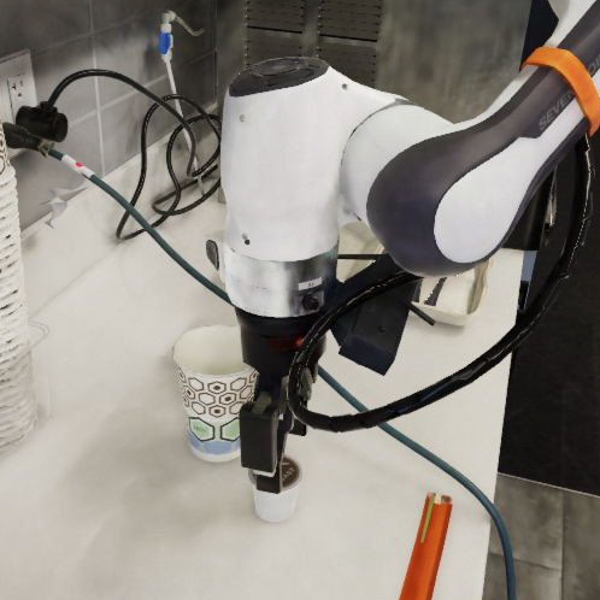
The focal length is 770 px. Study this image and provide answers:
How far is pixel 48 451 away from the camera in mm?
788

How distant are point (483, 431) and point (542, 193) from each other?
47.6cm

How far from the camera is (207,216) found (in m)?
1.284

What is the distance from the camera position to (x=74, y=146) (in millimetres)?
1037

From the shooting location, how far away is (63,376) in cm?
89.5

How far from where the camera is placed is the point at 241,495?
745 mm

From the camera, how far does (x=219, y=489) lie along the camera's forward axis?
0.751m

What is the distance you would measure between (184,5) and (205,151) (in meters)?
0.269

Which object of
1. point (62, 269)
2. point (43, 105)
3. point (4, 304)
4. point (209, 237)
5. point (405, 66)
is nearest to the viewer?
point (209, 237)

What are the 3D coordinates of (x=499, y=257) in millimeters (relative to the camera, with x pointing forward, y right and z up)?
(1198, 311, 67)

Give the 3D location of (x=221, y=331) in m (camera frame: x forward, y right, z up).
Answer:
(0.787, -0.079, -0.032)

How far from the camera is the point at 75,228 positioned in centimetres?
105.4

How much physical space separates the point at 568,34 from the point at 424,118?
10.6 cm

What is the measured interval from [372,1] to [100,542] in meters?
0.804

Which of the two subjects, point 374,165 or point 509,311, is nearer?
point 374,165

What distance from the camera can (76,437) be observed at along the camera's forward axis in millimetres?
807

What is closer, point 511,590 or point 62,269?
point 511,590
